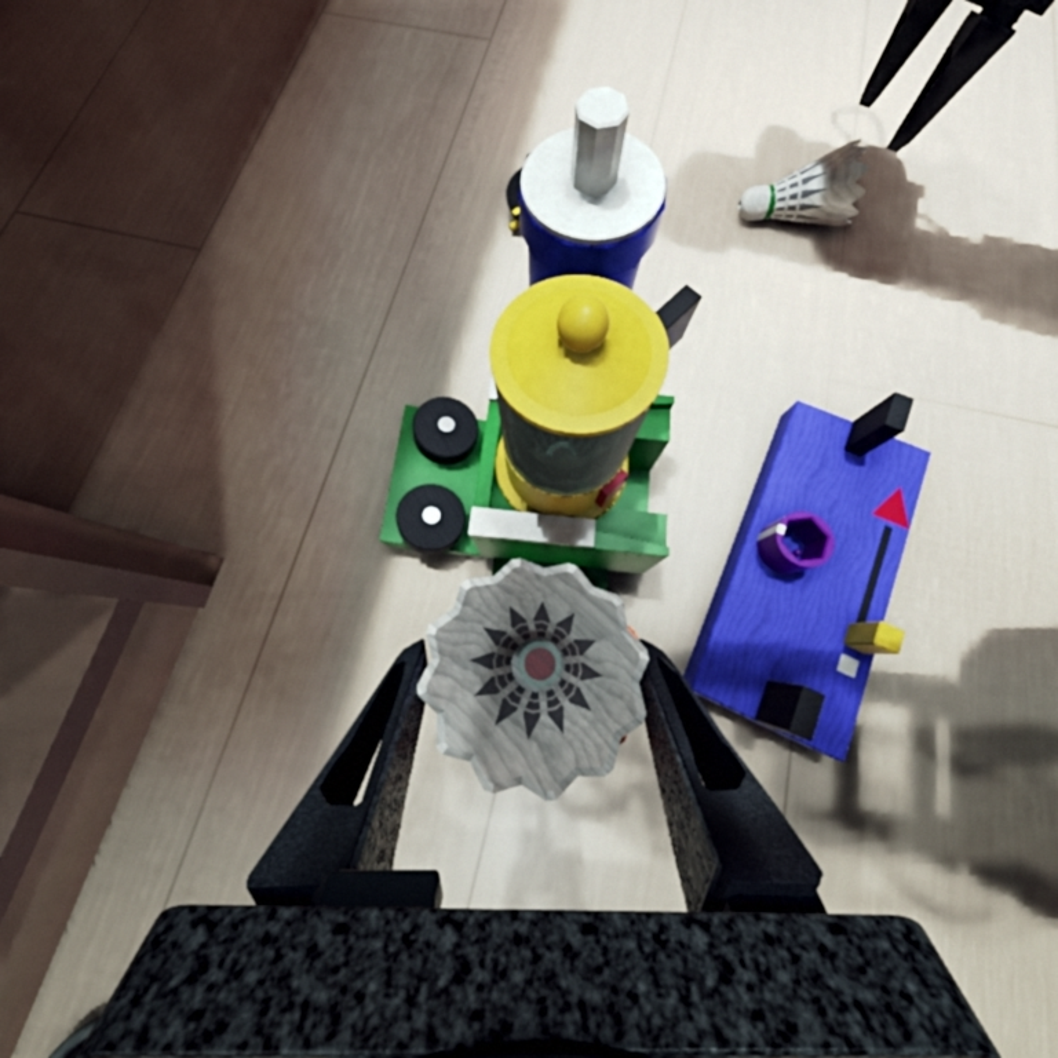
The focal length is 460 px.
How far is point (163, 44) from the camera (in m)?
0.509
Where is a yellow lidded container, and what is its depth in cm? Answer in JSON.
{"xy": [584, 371], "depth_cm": 18.0}
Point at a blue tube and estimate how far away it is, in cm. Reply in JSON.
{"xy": [615, 265], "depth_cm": 26.0}
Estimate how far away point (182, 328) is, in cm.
41.9
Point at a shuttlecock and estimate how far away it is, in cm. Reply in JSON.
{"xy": [557, 642], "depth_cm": 18.9}
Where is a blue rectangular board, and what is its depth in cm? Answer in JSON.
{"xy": [805, 521], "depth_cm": 31.9}
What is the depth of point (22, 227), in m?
0.449
